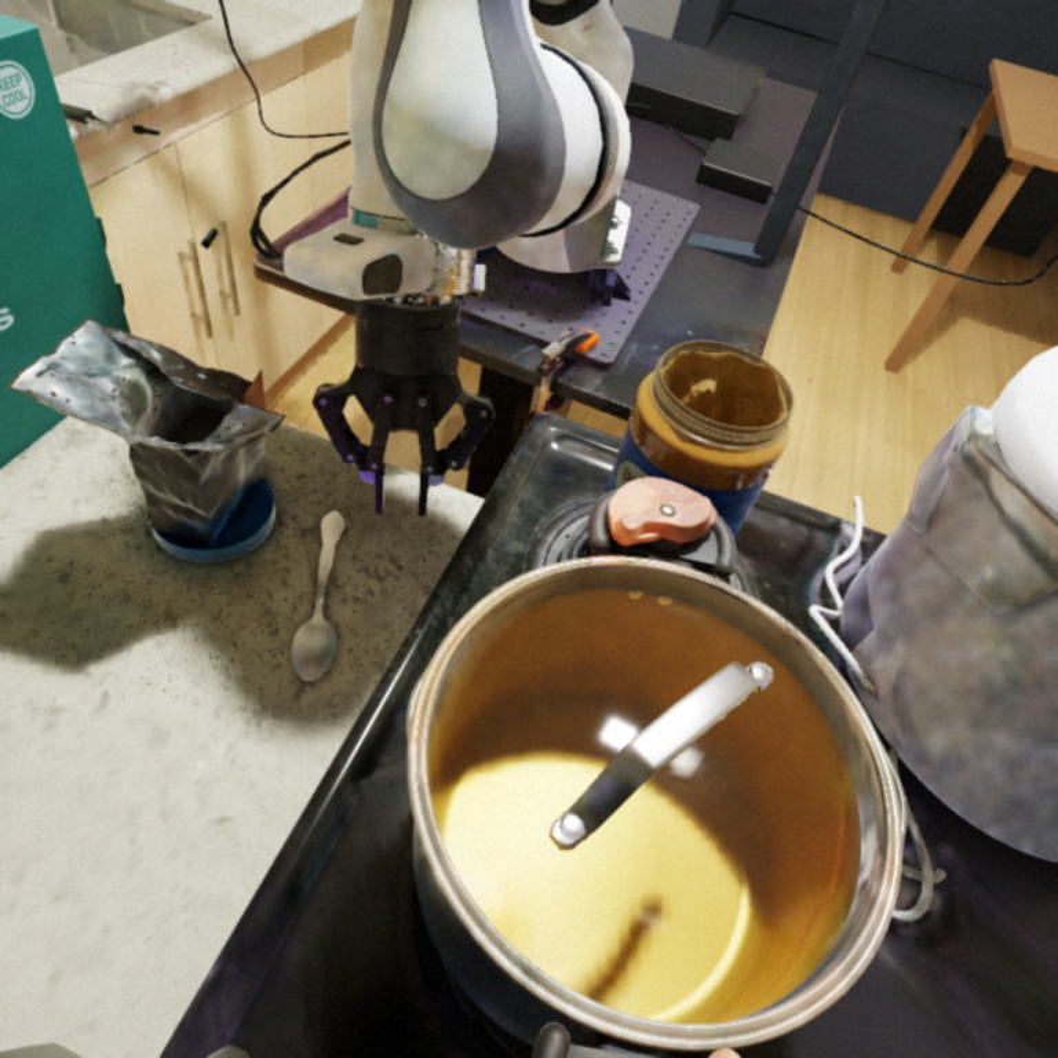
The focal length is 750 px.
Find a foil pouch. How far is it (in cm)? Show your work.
Pixel: (185, 455)
Edges: (78, 325), (248, 489)
Size in the image = √((248 - 78)² + (489 - 325)²) = 236 px
Physical size ≈ 17.1 cm
Depth = focal length · physical size / size in the image = 750 · 17.1 / 236 = 54.3 cm
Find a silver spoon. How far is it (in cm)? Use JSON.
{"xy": [316, 652], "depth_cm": 56.2}
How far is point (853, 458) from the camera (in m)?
2.21
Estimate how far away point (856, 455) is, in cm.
222.5
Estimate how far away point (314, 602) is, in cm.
59.1
